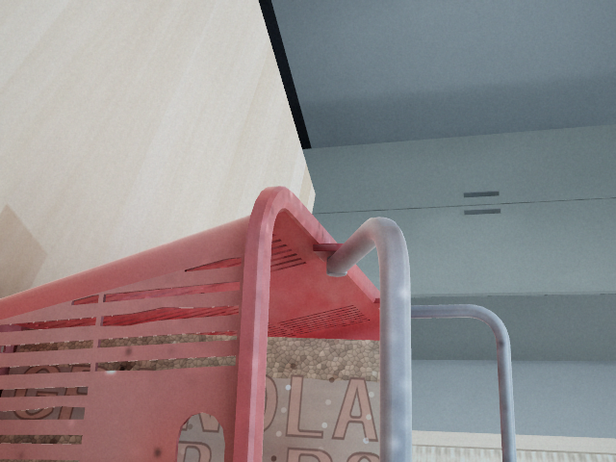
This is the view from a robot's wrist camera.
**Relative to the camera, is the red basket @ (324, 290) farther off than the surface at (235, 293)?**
yes

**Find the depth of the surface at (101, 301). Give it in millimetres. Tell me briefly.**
Looks like 203 millimeters.

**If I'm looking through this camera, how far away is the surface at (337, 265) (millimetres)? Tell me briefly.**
Looks like 229 millimeters.

